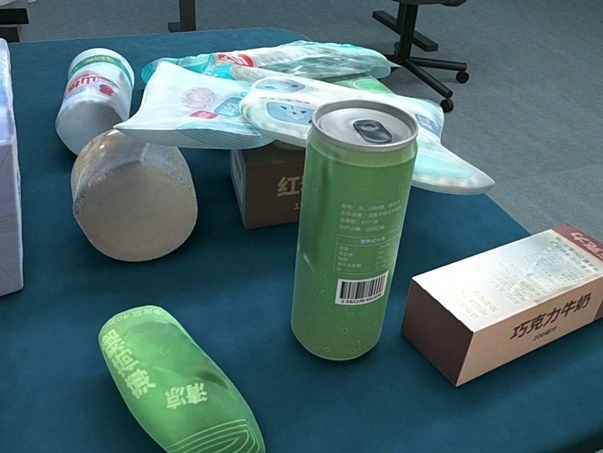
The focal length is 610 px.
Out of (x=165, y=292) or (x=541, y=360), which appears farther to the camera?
(x=165, y=292)

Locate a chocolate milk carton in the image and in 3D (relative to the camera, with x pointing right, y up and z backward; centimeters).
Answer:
(545, 272), at (15.1, -2.9, -38.0)

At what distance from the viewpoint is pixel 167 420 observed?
11.24 inches

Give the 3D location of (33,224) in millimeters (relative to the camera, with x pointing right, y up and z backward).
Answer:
(-202, 2, -460)

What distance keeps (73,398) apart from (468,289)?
0.761 feet

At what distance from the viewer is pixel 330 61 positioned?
0.624 m

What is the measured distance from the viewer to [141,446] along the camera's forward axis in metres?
0.313

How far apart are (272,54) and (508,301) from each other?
0.365 meters

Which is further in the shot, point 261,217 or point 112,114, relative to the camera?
point 112,114

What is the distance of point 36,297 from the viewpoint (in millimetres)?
397

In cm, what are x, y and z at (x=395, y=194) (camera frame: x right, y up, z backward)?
(4.6, 1.6, -30.3)

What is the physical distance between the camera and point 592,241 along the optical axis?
411mm

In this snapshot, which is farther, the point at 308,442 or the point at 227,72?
the point at 227,72

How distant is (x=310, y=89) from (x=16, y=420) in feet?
0.996

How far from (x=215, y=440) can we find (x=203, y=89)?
0.277 meters

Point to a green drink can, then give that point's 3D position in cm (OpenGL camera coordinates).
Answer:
(332,288), at (1.7, -3.3, -33.2)

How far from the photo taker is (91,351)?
363 millimetres

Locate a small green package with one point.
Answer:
(188,397)

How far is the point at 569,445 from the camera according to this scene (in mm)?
336

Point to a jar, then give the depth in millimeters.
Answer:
[124,196], 395 millimeters

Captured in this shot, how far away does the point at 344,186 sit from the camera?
0.971 ft
